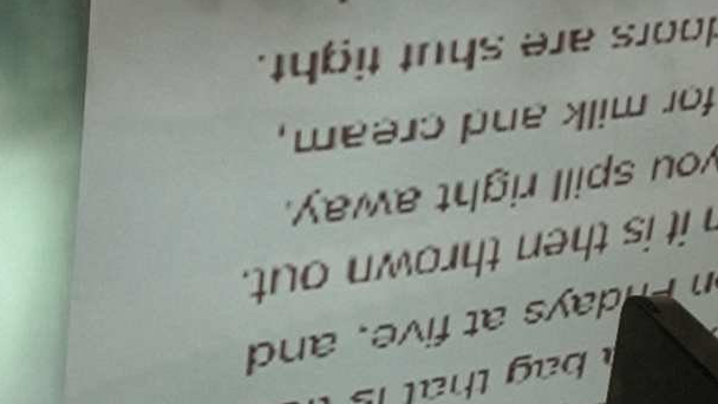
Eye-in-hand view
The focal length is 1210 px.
Of pixel (672,126) and pixel (183,121), the manipulator's fingertips sit nearer to pixel (183,121).
